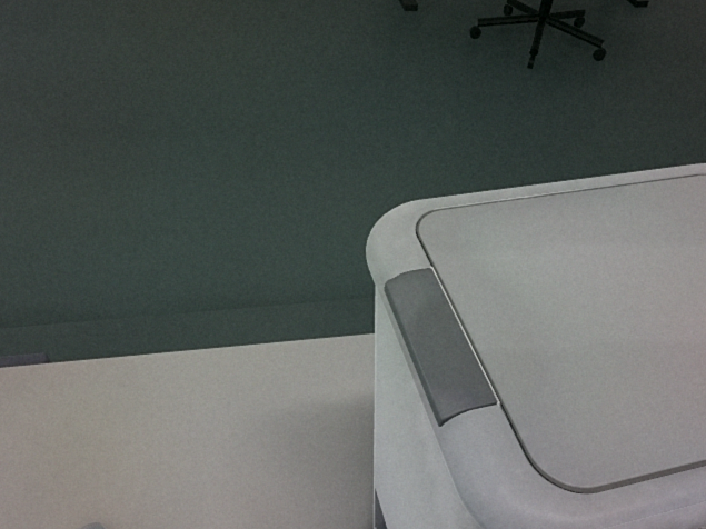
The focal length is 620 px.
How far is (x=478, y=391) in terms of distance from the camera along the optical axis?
0.787ft

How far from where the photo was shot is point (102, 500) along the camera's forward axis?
1.825 ft

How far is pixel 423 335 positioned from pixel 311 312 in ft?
4.832

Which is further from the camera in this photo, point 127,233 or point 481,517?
point 127,233

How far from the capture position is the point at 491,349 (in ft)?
0.837

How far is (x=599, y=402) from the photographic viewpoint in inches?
9.40

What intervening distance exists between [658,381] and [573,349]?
0.034 m

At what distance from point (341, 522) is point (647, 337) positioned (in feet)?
1.229

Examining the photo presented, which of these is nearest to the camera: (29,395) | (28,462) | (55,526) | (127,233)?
(55,526)

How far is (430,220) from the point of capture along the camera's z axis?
31.3 centimetres

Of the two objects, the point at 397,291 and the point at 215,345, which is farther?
the point at 215,345

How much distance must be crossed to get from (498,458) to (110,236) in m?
1.875

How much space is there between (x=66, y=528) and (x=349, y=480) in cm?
24.9

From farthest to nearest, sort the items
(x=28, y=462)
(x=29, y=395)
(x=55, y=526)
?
1. (x=29, y=395)
2. (x=28, y=462)
3. (x=55, y=526)

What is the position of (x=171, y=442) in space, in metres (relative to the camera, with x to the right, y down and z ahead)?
(-0.174, 0.172, 0.600)

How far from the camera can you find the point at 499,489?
0.214 m

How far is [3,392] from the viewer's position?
63.1cm

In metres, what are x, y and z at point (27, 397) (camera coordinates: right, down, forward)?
(-0.329, 0.134, 0.629)

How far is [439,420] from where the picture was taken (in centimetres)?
23.7

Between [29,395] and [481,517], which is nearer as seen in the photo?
[481,517]

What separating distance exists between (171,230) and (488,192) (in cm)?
173.3

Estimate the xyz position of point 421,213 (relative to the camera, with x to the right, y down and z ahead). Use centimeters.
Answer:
(3.5, -2.6, 31.8)

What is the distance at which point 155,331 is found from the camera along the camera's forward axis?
1.651 metres
